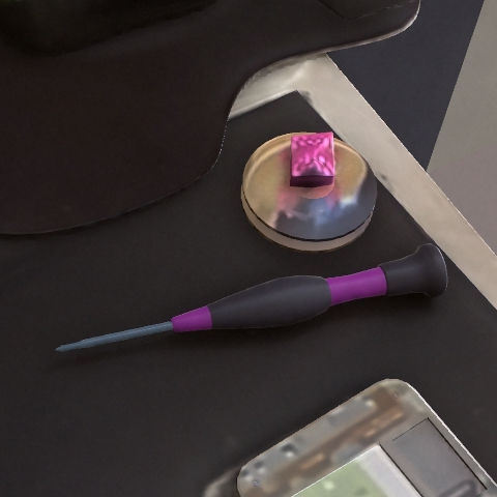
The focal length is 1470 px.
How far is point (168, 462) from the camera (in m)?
0.44
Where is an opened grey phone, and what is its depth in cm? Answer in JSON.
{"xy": [331, 436], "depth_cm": 44.1}
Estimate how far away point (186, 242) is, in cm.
48.7
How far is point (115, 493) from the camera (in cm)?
43.2
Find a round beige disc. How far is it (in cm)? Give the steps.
Position in the image: (299, 189)
Edges: (241, 193), (376, 193)
Size in the image = 376 - 241 = 135 px
Physical size ≈ 4.5 cm
Depth = focal length * physical size / size in the image = 1470 * 4.5 / 135 = 49.0 cm
